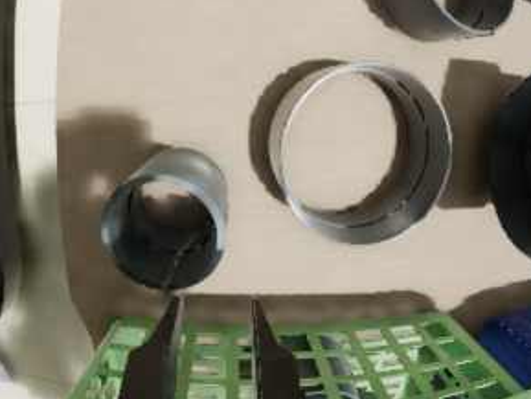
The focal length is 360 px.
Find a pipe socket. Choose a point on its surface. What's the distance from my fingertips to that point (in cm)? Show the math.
Where the fingertips would meet: at (216, 300), depth: about 13.3 cm
Pipe socket: at (168, 267), depth: about 18.6 cm
Forward = object depth - fingertip depth = 18.6 - 13.3 = 5.3 cm
Right of the fingertips: about -2.8 cm
Down from the fingertips: about 0.2 cm
Distance = sqrt(forward^2 + right^2 + down^2) = sqrt(5.3^2 + (-2.8)^2 + 0.2^2) = 6.0 cm
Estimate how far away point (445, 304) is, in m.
0.260
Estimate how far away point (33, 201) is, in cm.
39.4
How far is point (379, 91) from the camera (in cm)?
22.1
